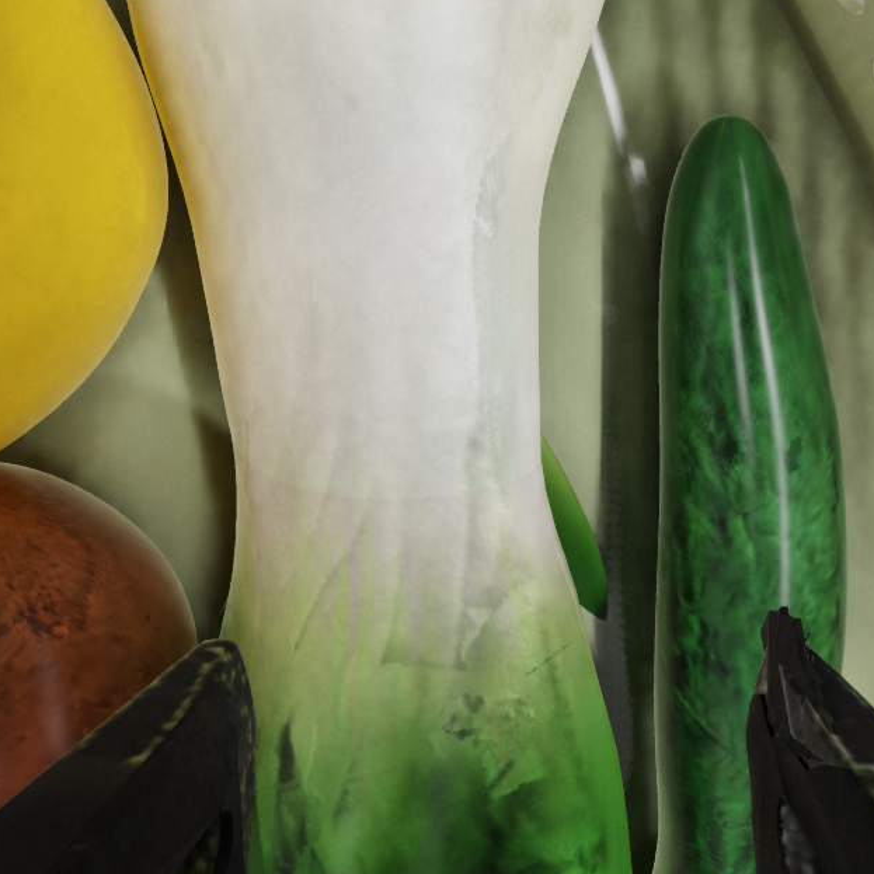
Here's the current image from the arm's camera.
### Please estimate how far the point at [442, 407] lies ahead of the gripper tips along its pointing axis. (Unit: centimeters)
2.5 cm from the fingertips.

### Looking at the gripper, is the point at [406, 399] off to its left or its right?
From what I can see, left.

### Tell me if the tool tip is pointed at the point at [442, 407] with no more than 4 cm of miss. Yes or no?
Yes

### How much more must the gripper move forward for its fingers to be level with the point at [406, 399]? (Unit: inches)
Looks like 1.0 in.

